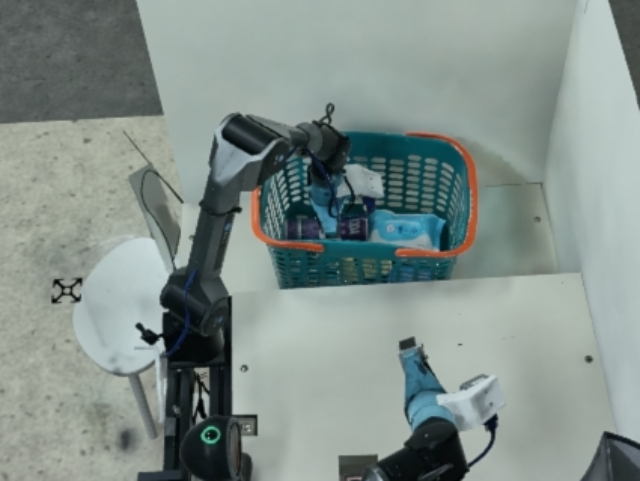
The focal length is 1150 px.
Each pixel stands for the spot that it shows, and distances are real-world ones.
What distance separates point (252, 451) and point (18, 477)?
3.440 feet

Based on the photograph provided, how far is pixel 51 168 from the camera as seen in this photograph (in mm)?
3162

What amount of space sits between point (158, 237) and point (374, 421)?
2.655 feet

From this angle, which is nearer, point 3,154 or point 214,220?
point 214,220

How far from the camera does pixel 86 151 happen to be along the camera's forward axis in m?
3.193

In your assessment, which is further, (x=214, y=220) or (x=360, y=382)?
(x=360, y=382)

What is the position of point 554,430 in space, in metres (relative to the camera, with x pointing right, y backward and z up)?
(0.367, -1.801, -0.297)

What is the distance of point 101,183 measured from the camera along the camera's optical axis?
10.261ft

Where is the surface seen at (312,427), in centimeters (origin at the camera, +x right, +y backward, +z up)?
(-1.2, -181.5, -29.4)

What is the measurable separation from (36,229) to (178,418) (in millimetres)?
1345

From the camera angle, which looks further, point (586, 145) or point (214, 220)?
point (586, 145)

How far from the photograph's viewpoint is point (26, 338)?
9.357 ft

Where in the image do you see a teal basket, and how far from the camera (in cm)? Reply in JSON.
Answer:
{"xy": [375, 147], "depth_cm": 209.5}

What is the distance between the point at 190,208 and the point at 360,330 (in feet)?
1.683

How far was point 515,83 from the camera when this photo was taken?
203.1 cm

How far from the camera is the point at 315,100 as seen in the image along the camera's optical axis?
2038mm

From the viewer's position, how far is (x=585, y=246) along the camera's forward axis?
193.6 centimetres

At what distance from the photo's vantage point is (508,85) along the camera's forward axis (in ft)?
6.672
